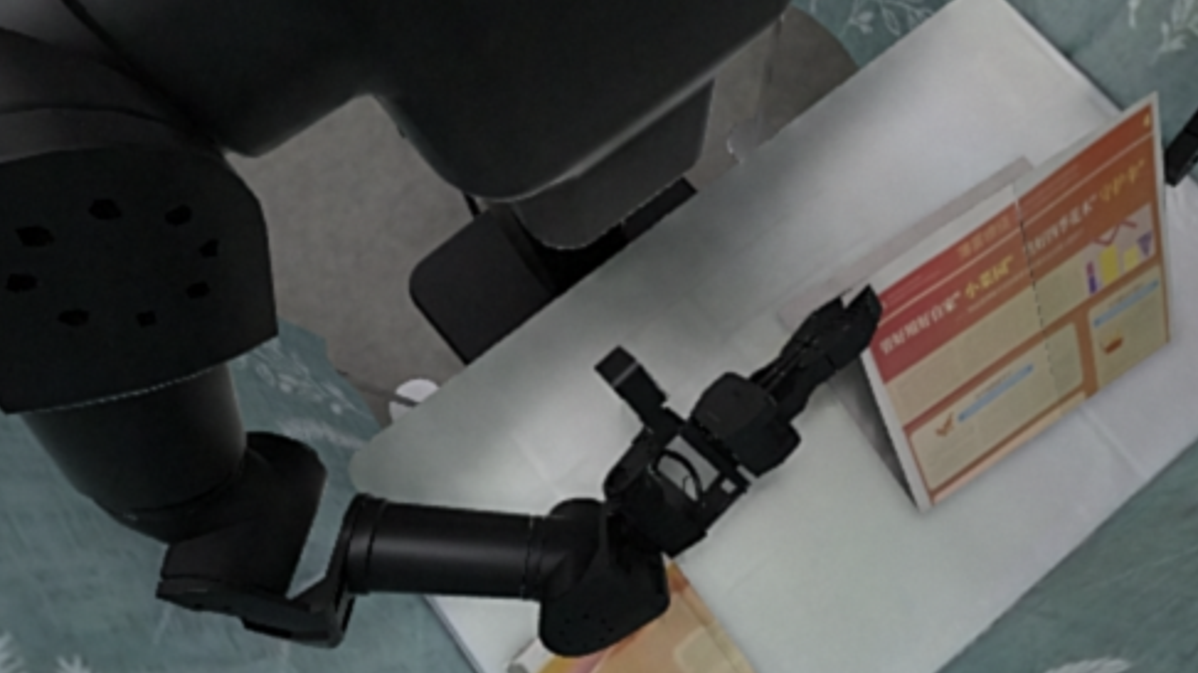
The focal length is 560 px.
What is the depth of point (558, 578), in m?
0.46
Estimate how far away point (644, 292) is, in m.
0.65
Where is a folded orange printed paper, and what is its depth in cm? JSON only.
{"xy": [1051, 252], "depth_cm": 54.0}
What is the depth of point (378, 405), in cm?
138.7
